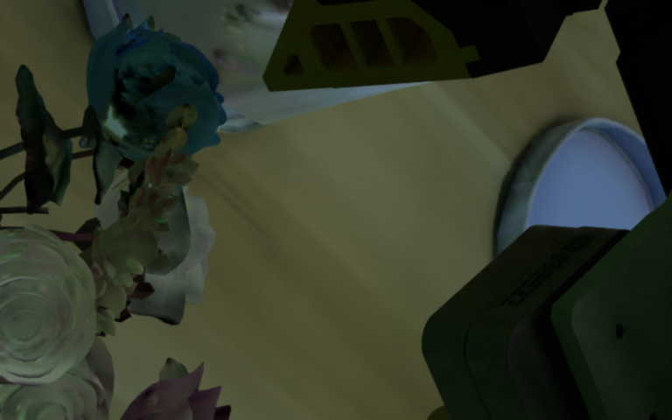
Prompt: Work out whether the surface at (669, 367) or the surface at (41, 248) is the more distant one.
Response: surface at (41, 248)

Prompt: What is the true 3D distance from the surface at (41, 248) to the surface at (669, 367)? In centimetres, please. Digits only.
Response: 15.2

Prompt: The surface at (588, 108) — depth? In centimetres, please. Digits only.
Response: 101.4

Prompt: Report the depth value at the surface at (283, 42). In centimetres, please. Digits only.
Response: 55.1

Prompt: Along the camera's viewing axis, how much farther is the surface at (282, 6) than the surface at (625, 333)? In centimetres, please. Digits only.
Response: 29.0

Prompt: How far does the surface at (219, 318) lie from the point of view of this shot? In centimetres, please. Digits only.
Response: 84.7

Prompt: How far apart are the surface at (588, 108) and the surface at (219, 318) in real space, point to point? In centimetres, please. Digits only.
Response: 22.8

